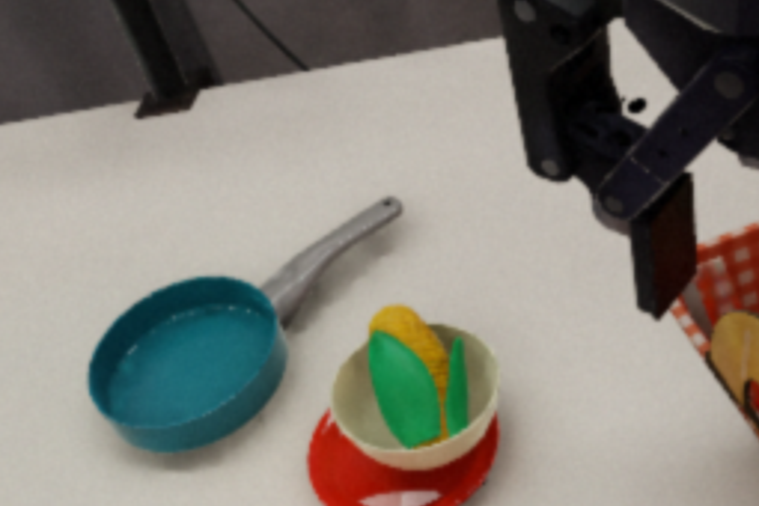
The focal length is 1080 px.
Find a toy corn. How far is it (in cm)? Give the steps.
Pixel: (415, 406)
Edge pixels: (372, 380), (466, 369)
Size in the image = sqrt((466 - 372)^2 + (380 - 369)^2) = 95 px
Actual size ≈ 4.4 cm
Distance from the camera = focal length * actual size / size in the image = 1080 * 4.4 / 95 = 50.0 cm
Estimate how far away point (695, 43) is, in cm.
22.2
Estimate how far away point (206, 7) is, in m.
1.397
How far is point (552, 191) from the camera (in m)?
0.613
